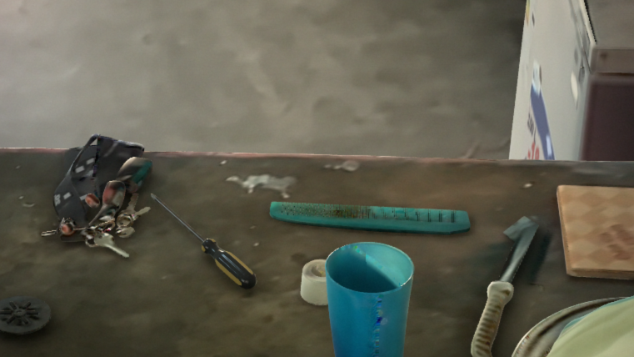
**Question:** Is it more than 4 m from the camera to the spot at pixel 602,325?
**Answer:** no

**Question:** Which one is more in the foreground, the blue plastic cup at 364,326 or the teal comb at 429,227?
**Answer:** The nearer one is the blue plastic cup.

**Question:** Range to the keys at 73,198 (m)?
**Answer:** It's about 2.22 m away.

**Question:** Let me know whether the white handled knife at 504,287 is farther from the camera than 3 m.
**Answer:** no

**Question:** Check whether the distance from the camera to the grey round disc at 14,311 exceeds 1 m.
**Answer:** yes

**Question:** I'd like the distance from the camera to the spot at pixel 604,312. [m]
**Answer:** Maybe 2.02 m.

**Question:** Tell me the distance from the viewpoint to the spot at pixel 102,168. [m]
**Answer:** Estimated at 2.30 m.

